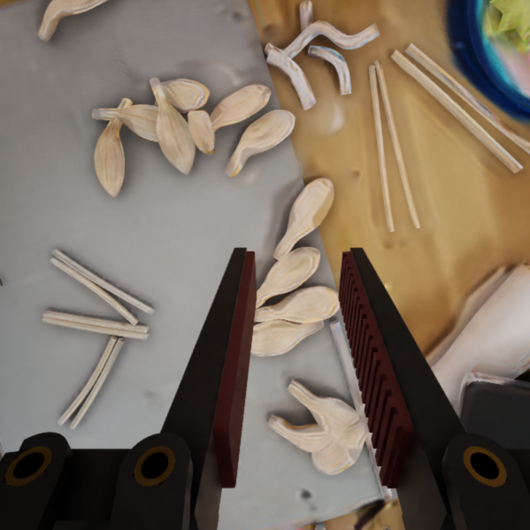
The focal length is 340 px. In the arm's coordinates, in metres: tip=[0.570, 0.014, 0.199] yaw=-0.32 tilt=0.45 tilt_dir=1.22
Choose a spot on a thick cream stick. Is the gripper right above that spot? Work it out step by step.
Thick cream stick: pixel (424, 80)
Where the gripper would land: (287, 254)
Offset right in the image ≈ 0.103 m
Offset up in the image ≈ 0.132 m
Image right, in the arm's axes = (cos(yaw), sin(yaw)) = (cos(-0.32), sin(-0.32)) = (0.949, -0.315)
Image up, in the arm's axes = (-sin(yaw), cos(yaw)) = (0.315, 0.949)
Move = offset right * image right + offset up * image up = 0.103 * (0.949, -0.315) + 0.132 * (0.315, 0.949) = (0.139, 0.093) m
Goal = tip + move = (0.570, 0.014) + (0.139, 0.093) = (0.709, 0.107) m
Length of the move = sqrt(0.139^2 + 0.093^2) = 0.167 m
Lined up (within 0.02 m)? 0.167 >= 0.02, so no
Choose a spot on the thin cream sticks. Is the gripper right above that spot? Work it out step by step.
Thin cream sticks: pixel (384, 172)
Where the gripper would land: (287, 254)
Offset right in the image ≈ 0.074 m
Offset up in the image ≈ 0.063 m
Image right, in the arm's axes = (cos(yaw), sin(yaw)) = (cos(-0.32), sin(-0.32)) = (0.949, -0.315)
Image up, in the arm's axes = (-sin(yaw), cos(yaw)) = (0.315, 0.949)
Move = offset right * image right + offset up * image up = 0.074 * (0.949, -0.315) + 0.063 * (0.315, 0.949) = (0.090, 0.036) m
Goal = tip + move = (0.570, 0.014) + (0.090, 0.036) = (0.660, 0.050) m
Length of the move = sqrt(0.090^2 + 0.036^2) = 0.097 m
Lined up (within 0.02 m)? 0.097 >= 0.02, so no
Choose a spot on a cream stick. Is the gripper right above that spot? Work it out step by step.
Cream stick: pixel (71, 410)
Where the gripper would land: (287, 254)
Offset right in the image ≈ -0.165 m
Offset up in the image ≈ -0.119 m
Image right, in the arm's axes = (cos(yaw), sin(yaw)) = (cos(-0.32), sin(-0.32)) = (0.949, -0.315)
Image up, in the arm's axes = (-sin(yaw), cos(yaw)) = (0.315, 0.949)
Move = offset right * image right + offset up * image up = -0.165 * (0.949, -0.315) + (-0.119) * (0.315, 0.949) = (-0.194, -0.061) m
Goal = tip + move = (0.570, 0.014) + (-0.194, -0.061) = (0.376, -0.047) m
Length of the move = sqrt((-0.194)^2 + (-0.061)^2) = 0.203 m
Lined up (within 0.02 m)? 0.203 >= 0.02, so no
